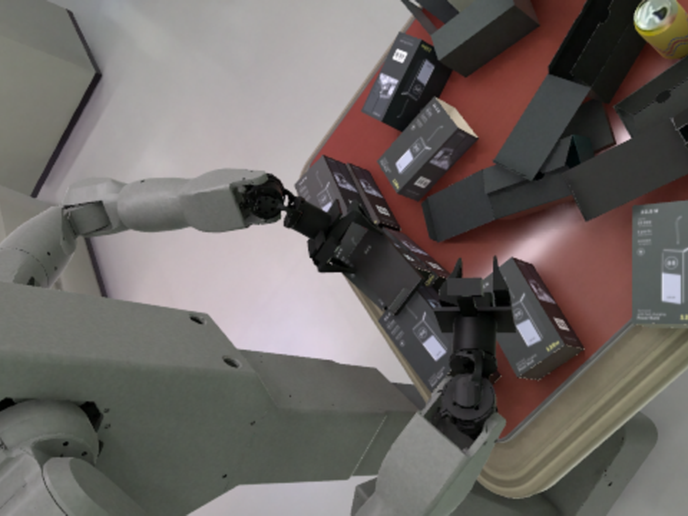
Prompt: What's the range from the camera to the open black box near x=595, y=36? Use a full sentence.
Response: Seen from the camera, the open black box near x=595, y=36 lies at a depth of 1.1 metres.

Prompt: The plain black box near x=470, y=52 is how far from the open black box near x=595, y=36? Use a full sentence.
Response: Taking depth into account, the open black box near x=595, y=36 and the plain black box near x=470, y=52 are 0.3 metres apart.

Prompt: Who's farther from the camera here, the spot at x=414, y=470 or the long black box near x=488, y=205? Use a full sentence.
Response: As for the spot at x=414, y=470 and the long black box near x=488, y=205, the farther away is the long black box near x=488, y=205.

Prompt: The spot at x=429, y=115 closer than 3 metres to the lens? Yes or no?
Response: yes

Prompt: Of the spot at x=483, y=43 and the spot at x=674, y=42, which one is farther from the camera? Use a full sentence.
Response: Between the spot at x=674, y=42 and the spot at x=483, y=43, the one lying at greater depth is the spot at x=483, y=43.

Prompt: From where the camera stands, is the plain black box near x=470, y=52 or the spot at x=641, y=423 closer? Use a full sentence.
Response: Weighing the plain black box near x=470, y=52 against the spot at x=641, y=423 for camera distance, the nearer is the plain black box near x=470, y=52.

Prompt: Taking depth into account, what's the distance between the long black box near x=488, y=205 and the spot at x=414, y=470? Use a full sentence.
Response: Between the long black box near x=488, y=205 and the spot at x=414, y=470, the distance is 0.6 metres.

